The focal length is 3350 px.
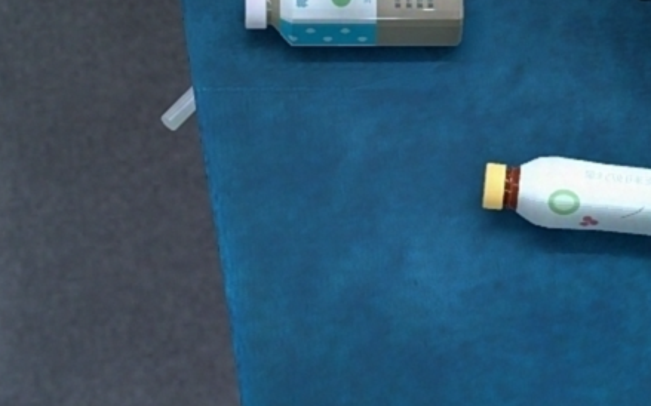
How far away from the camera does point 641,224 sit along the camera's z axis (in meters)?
2.92

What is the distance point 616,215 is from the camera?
2.92m

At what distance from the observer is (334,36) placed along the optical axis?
3020 mm

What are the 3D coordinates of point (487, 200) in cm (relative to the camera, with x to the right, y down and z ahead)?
(14.2, -0.2, 293.6)

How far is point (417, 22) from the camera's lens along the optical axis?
9.849 ft

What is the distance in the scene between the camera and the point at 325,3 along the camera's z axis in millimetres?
3001

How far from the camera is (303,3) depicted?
3.00m

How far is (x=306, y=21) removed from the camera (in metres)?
3.00

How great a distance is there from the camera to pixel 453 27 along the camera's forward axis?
3.01 metres

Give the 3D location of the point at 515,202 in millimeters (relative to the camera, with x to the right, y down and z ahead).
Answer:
(166, -1, 2935)

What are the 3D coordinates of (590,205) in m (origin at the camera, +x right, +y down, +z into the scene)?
(0.231, 0.002, 2.919)

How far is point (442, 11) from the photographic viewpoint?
118.11 inches

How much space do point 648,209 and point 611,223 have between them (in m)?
0.04
